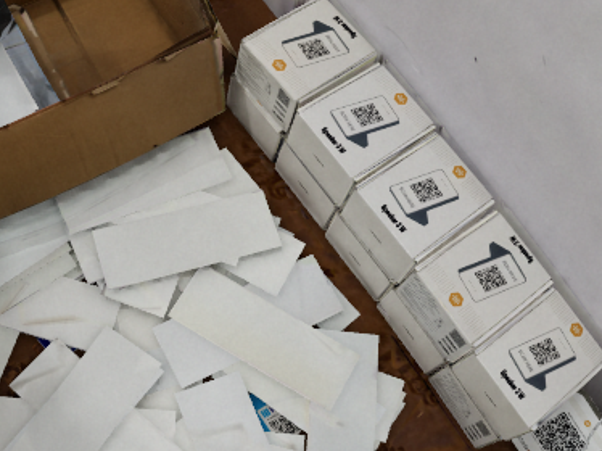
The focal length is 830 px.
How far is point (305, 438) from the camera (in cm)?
112.5
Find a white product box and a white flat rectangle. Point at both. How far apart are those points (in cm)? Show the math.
White product box: pixel (298, 63), depth: about 118.3 cm
White flat rectangle: pixel (213, 231), depth: about 121.9 cm
Difference across the image: about 27.3 cm
Depth difference = 121.9 - 118.3 = 3.6 cm
Straight-line distance = sqrt(difference across the image^2 + depth difference^2) = sqrt(27.3^2 + 3.6^2) = 27.5 cm
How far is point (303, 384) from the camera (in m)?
1.146
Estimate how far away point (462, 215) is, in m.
1.107
